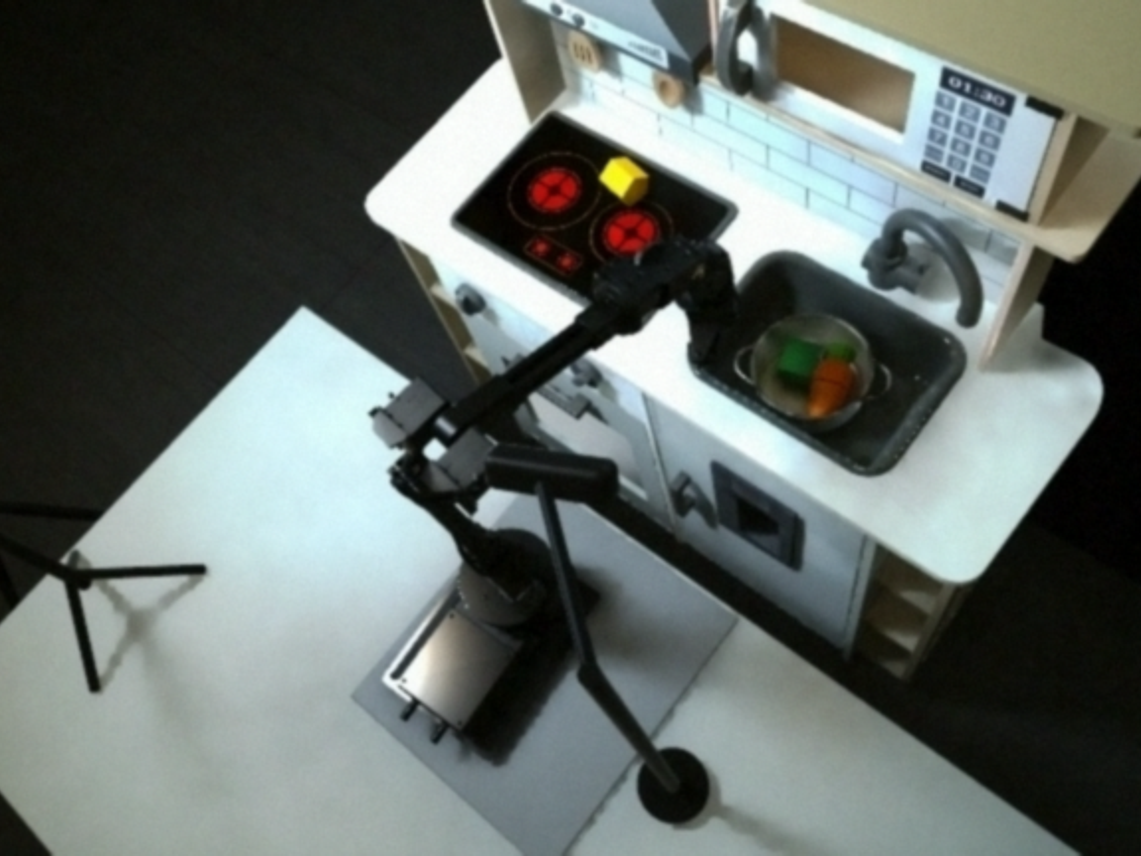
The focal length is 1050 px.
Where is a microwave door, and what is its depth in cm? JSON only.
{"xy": [860, 72], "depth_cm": 77.7}
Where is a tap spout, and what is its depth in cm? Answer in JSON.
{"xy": [949, 252], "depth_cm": 92.2}
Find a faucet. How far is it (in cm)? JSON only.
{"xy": [900, 270], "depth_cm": 103.4}
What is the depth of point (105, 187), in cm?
212.1
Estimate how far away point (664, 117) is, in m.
1.175
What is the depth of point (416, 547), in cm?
117.8
